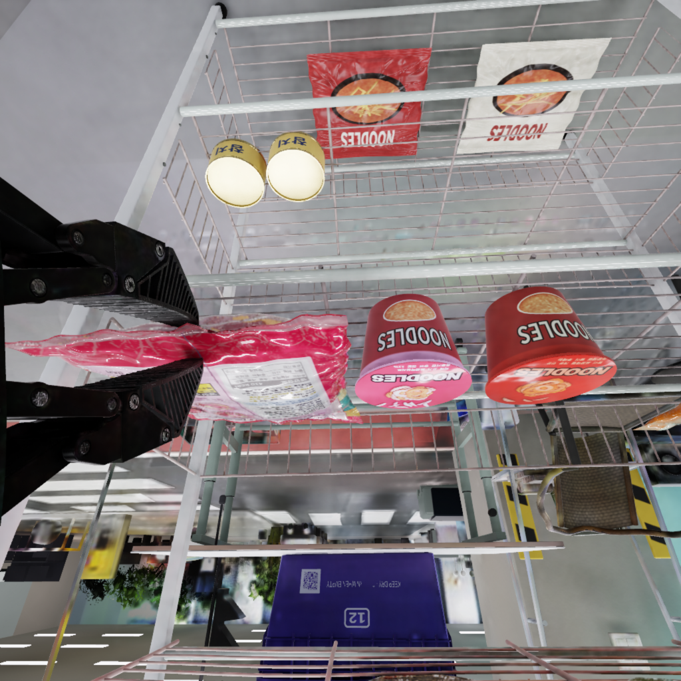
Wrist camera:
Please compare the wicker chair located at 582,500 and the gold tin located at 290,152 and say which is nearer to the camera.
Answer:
The gold tin.
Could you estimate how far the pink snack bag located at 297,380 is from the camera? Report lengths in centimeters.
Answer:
21.4 centimeters.
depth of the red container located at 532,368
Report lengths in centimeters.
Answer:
26.7 centimeters.
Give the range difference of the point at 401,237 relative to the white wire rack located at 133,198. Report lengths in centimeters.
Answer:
68.4 centimeters.
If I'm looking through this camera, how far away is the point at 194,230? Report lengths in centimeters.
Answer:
100.0 centimeters.
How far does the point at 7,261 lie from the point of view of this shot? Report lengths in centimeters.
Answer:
10.3 centimeters.
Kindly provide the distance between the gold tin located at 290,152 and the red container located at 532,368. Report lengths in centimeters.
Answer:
36.4 centimeters.
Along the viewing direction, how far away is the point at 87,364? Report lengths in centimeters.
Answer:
20.7 centimeters.
